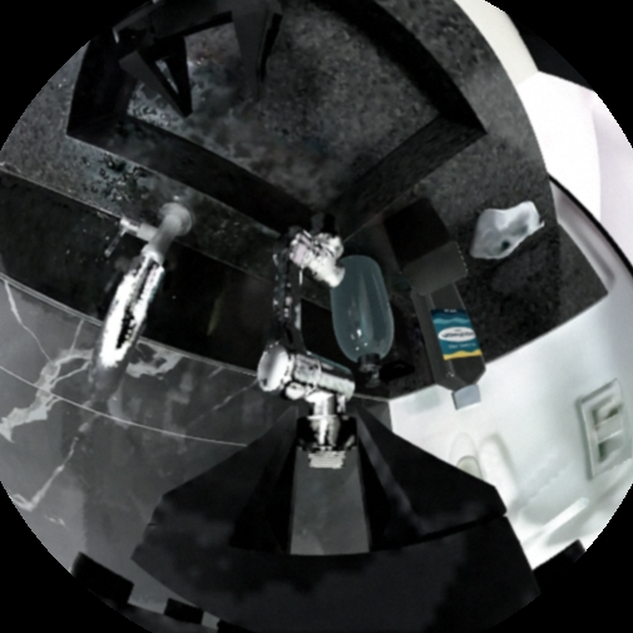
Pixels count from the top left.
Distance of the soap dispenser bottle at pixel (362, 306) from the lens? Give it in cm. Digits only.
28.1
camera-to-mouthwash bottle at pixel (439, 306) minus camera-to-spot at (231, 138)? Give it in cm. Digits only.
7.4
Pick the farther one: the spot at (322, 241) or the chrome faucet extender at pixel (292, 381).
spot at (322, 241)
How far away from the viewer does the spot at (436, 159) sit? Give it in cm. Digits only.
22.4
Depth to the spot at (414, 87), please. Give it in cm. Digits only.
20.7
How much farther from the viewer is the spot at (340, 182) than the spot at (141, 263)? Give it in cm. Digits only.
26.1
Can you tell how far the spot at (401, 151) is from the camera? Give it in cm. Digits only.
28.2
